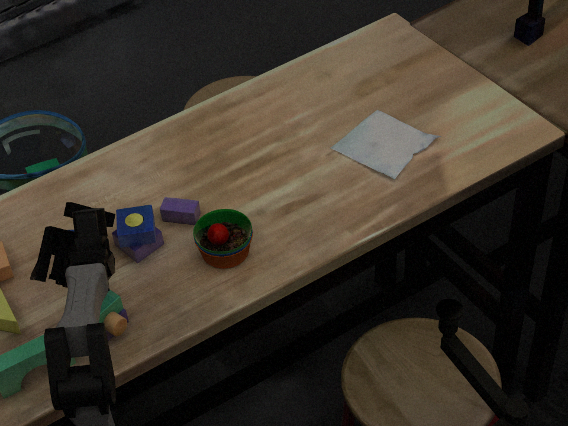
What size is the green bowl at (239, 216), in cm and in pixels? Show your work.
True size ≈ 11.8 cm
Opposite edges: (193, 231), (251, 231)
Size in the image = 251 - 193 = 58 px
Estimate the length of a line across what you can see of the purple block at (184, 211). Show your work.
True size ≈ 8.8 cm
Opposite edges: (159, 208), (200, 213)
Size in the image = √((200 - 159)² + (213 - 208)²) = 41 px
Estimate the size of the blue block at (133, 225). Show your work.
True size ≈ 7.8 cm
Opposite edges: (117, 228), (154, 223)
Size in the image = √((154 - 117)² + (228 - 223)²) = 37 px
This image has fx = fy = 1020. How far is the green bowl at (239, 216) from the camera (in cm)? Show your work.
Depth = focal length × true size / size in the image = 1020 × 11.8 / 58 = 207.5 cm
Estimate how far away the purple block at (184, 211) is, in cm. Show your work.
Depth = focal length × true size / size in the image = 1020 × 8.8 / 41 = 218.9 cm
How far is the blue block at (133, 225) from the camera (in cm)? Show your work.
Depth = focal length × true size / size in the image = 1020 × 7.8 / 37 = 215.0 cm
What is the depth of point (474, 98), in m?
2.354
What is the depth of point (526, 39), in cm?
245.1
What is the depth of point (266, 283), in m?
2.040
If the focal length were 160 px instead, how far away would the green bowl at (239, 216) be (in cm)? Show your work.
Depth = focal length × true size / size in the image = 160 × 11.8 / 58 = 32.6 cm
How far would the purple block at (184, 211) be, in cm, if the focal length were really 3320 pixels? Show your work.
Depth = focal length × true size / size in the image = 3320 × 8.8 / 41 = 712.6 cm
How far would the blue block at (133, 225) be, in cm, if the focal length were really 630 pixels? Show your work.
Depth = focal length × true size / size in the image = 630 × 7.8 / 37 = 132.8 cm
